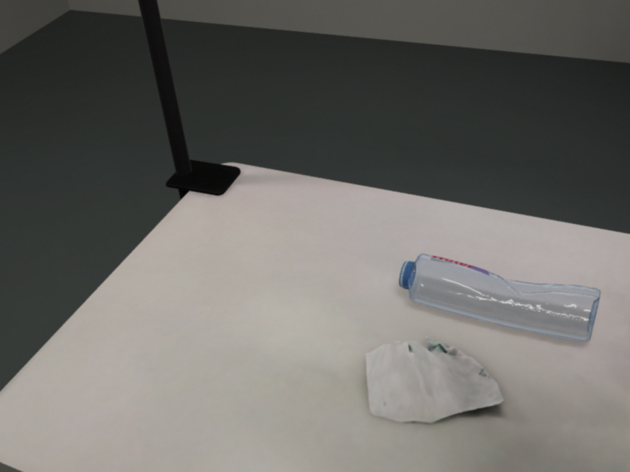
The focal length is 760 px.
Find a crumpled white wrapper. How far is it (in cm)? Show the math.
Location: (408, 386)
Edge pixels: (367, 388), (485, 370)
Span in the image = sqrt((485 - 367)^2 + (388 - 370)^2) = 119 px
True span: about 12.5 cm
Distance = focal length * true span / span in the image = 760 * 12.5 / 119 = 79.8 cm
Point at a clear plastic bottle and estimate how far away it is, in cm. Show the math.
Location: (430, 276)
Edge pixels: (408, 279), (595, 317)
Span in the image = sqrt((595 - 408)^2 + (317 - 279)^2) = 191 px
True span: about 20.1 cm
Distance = focal length * true span / span in the image = 760 * 20.1 / 191 = 80.0 cm
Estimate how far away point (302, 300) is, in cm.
93.7
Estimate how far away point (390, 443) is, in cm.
76.1
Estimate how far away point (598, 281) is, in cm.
90.6
